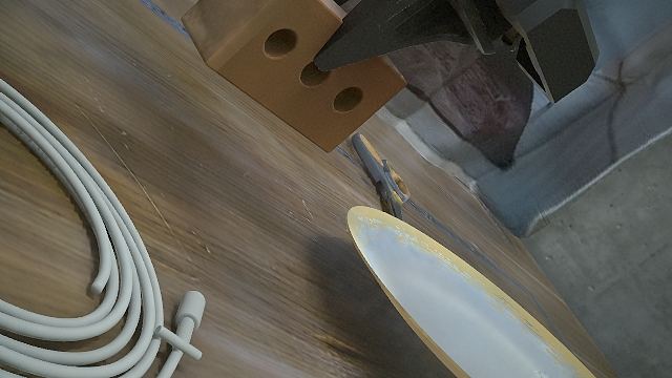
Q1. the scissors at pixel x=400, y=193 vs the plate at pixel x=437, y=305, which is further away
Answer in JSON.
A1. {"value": "scissors"}

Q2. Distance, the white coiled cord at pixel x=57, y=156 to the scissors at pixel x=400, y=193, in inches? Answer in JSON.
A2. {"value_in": 21.5}

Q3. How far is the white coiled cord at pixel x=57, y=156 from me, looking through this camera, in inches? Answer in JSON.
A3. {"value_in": 15.1}

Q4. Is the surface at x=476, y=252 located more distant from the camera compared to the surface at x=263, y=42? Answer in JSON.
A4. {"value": true}

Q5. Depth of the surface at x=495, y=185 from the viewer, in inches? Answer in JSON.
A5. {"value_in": 55.9}

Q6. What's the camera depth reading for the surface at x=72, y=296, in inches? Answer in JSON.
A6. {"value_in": 13.3}

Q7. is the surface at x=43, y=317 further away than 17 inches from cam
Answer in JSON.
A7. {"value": false}

